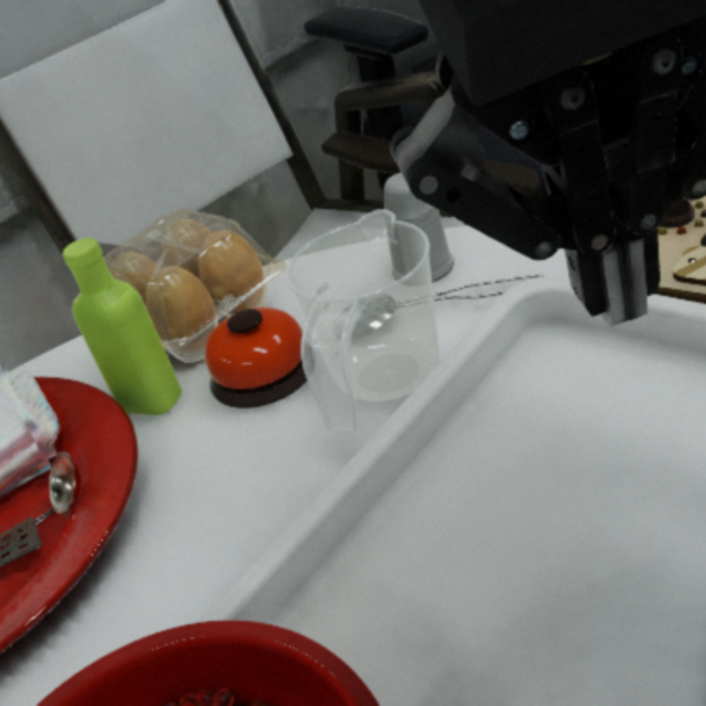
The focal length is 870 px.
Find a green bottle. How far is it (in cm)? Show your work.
Position in the image: (95, 316)
Opposite edges: (74, 241), (160, 415)
Span in the image = sqrt((160 - 74)^2 + (415 - 241)^2) = 194 px
True span: about 12.2 cm
Distance from the camera = focal length * true span / span in the image = 870 * 12.2 / 194 = 54.7 cm
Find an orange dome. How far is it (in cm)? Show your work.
Position in the image: (263, 339)
Opposite edges: (247, 309), (263, 404)
Span in the image = sqrt((263 - 247)^2 + (404 - 309)^2) = 96 px
True span: about 6.2 cm
Distance from the camera = focal length * true span / span in the image = 870 * 6.2 / 96 = 56.2 cm
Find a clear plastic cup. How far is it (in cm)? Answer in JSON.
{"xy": [388, 322], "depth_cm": 47.0}
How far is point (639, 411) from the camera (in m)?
0.455
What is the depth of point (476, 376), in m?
0.495
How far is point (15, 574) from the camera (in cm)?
47.2
